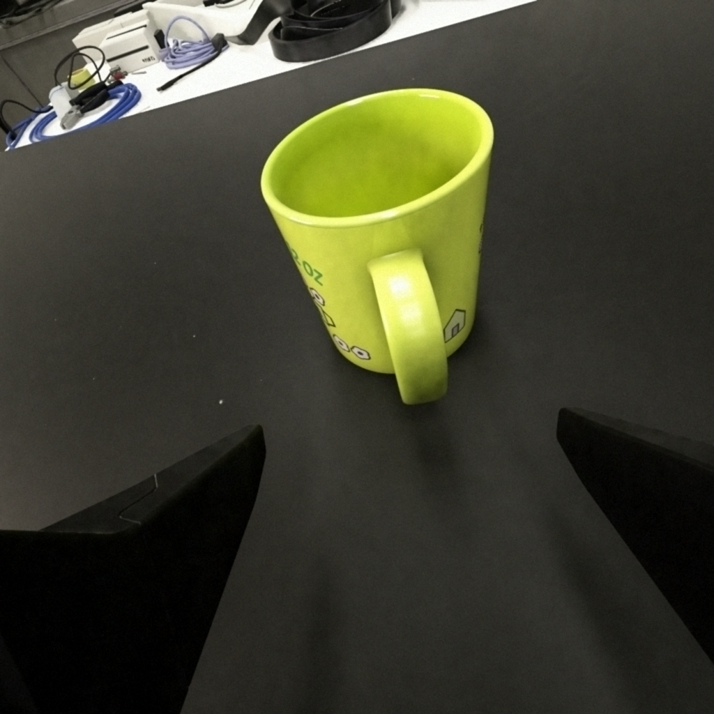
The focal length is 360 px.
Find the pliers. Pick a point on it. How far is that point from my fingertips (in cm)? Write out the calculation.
Where the fingertips would meet: at (409, 433), depth ≈ 10.8 cm
Pliers: at (74, 111), depth ≈ 63.6 cm
Ahead = object depth - fingertip depth = 63.6 - 10.8 = 52.8 cm
Right of the fingertips ≈ -50.8 cm
Down from the fingertips ≈ -45.1 cm
Straight-line distance = sqrt(ahead^2 + right^2 + down^2) = sqrt(52.8^2 + (-50.8)^2 + (-45.1)^2) = 86.0 cm
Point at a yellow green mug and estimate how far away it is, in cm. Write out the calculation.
Location: (419, 158)
Edge pixels: (356, 364), (384, 92)
Span in the image = sqrt((384 - 356)^2 + (364 - 92)^2) = 273 px
True span ≈ 12.1 cm
Distance from the camera = focal length * true span / span in the image = 360 * 12.1 / 273 = 16.0 cm
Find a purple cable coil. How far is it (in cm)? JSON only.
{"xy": [201, 52], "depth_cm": 68.0}
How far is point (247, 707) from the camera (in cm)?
12.8
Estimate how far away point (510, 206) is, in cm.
24.1
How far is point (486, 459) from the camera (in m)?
0.157
